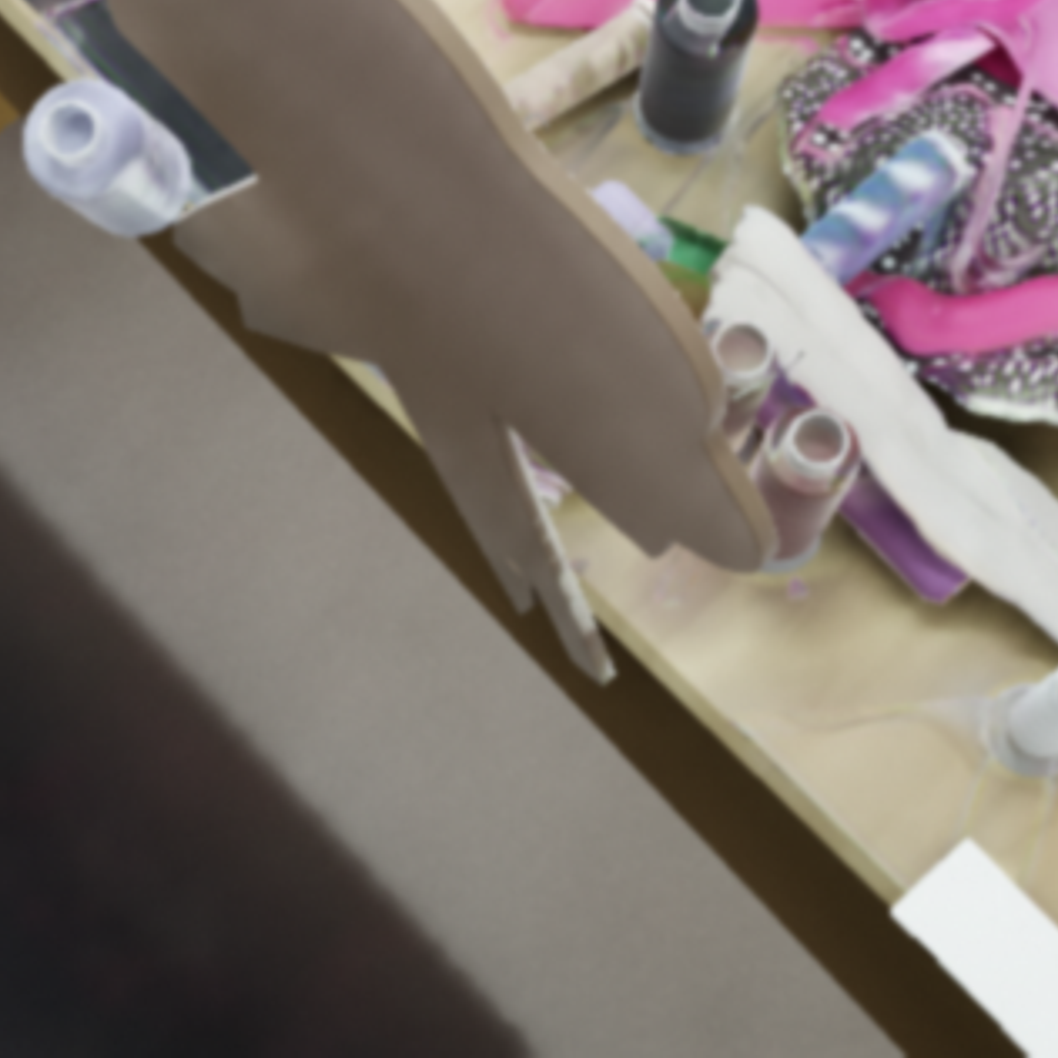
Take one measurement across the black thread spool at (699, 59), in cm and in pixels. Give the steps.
Physical span ~ 2.0 cm
Endpoints: (646, 46), (743, 71)
Span in the image = sqrt((743 - 646)**2 + (71 - 46)**2) = 100 px
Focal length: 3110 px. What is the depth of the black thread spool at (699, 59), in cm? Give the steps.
Distance = focal length * physical span / span in the image = 3110 * 2.0 / 100 = 62.2 cm
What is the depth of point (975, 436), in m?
0.66
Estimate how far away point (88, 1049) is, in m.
1.37
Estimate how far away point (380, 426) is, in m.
0.94
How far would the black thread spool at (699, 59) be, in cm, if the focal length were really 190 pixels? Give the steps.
Distance = focal length * physical span / span in the image = 190 * 2.0 / 100 = 3.8 cm
